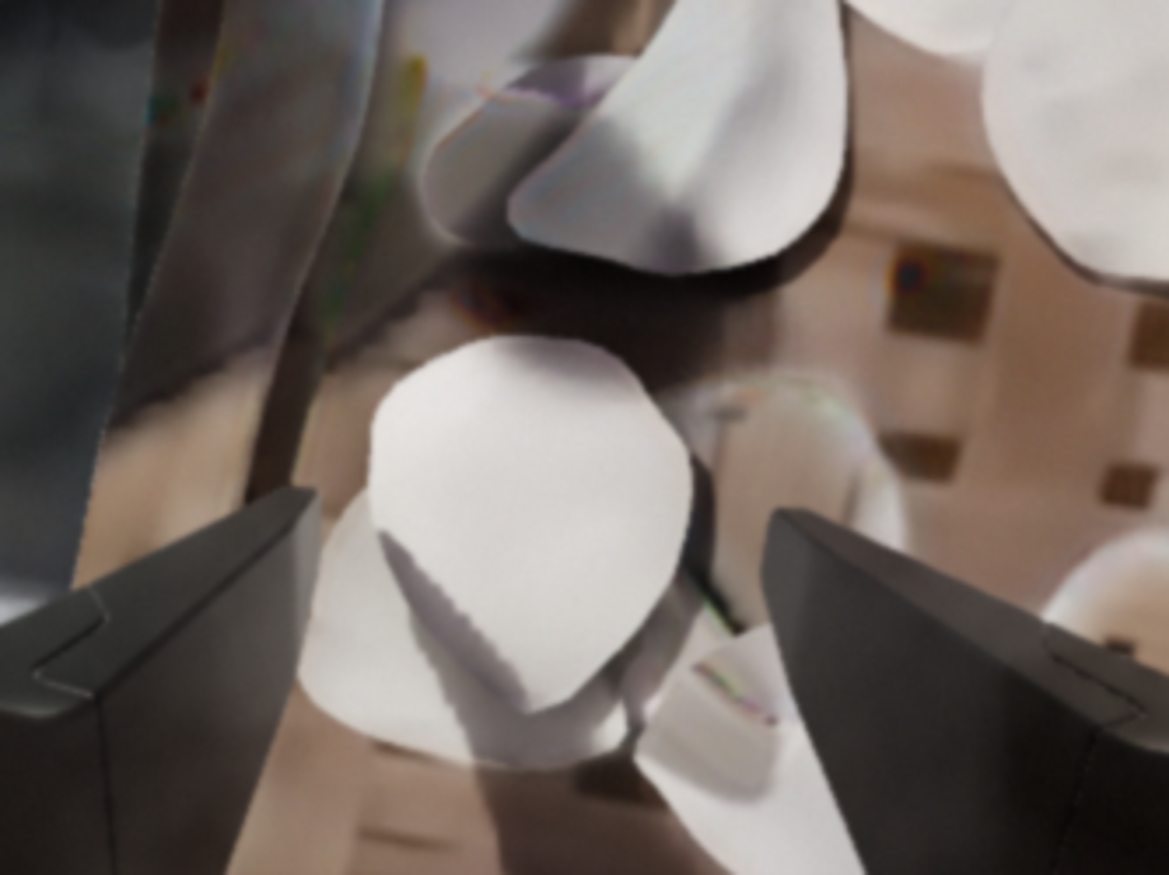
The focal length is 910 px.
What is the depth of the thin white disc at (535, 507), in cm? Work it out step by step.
Physical size ≈ 4.5 cm
Edges: (406, 378), (647, 619)
Apparent size = √((647 − 406)² + (619 − 378)²) = 341 px
Depth = focal length × physical size / apparent size = 910 × 4.5 / 341 = 12.0 cm
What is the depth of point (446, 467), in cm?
11.7
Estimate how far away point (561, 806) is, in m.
0.13
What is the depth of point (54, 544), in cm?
16.8
